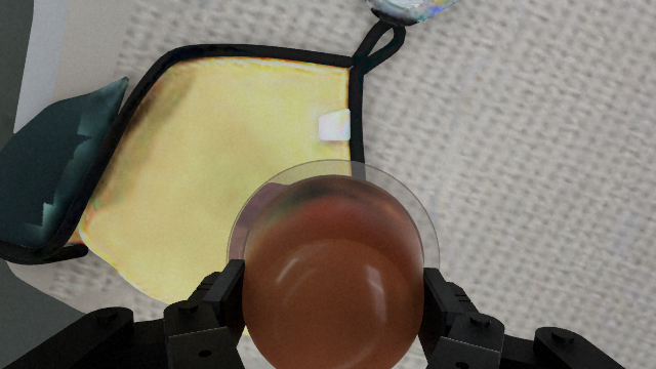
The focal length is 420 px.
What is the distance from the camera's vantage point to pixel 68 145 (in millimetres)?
265

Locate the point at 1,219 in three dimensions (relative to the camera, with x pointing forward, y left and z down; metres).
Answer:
(0.276, 0.213, 0.023)

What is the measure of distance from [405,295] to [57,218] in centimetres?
24.3

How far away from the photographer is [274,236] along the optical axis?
0.136 metres

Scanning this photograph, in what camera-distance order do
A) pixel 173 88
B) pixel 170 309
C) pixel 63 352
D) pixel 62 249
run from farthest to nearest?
pixel 62 249
pixel 173 88
pixel 170 309
pixel 63 352

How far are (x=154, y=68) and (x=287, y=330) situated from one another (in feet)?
0.619

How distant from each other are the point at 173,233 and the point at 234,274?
0.155 m

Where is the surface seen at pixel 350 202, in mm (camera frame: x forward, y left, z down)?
(144, -7, 6)

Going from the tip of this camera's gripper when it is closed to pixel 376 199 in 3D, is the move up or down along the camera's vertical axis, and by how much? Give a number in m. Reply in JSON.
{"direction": "up", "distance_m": 0.033}

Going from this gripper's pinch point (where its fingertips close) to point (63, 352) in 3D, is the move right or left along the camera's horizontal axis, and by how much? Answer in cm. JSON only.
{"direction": "left", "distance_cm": 5.8}

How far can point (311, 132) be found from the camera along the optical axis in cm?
27.4

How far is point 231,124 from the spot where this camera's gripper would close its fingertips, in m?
0.153

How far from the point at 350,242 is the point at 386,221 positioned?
2.0cm

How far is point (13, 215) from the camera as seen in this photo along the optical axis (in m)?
0.275

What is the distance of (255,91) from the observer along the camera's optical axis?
0.269 meters

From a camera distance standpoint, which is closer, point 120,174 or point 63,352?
point 63,352

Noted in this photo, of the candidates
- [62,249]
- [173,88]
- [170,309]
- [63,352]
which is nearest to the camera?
[63,352]

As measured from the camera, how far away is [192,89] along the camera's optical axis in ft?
0.861

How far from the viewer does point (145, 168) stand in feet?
0.874

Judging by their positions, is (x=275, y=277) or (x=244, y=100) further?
(x=244, y=100)

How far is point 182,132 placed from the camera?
0.265 metres

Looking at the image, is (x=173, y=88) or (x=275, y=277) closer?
(x=275, y=277)

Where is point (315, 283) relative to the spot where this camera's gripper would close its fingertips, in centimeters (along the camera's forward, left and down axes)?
(-2.8, 0.6, -0.9)

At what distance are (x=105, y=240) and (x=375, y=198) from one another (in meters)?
0.202

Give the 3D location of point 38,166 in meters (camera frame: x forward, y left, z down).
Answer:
(0.269, 0.184, -0.011)

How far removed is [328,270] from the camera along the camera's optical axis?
12.5 cm

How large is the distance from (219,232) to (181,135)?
0.216 ft
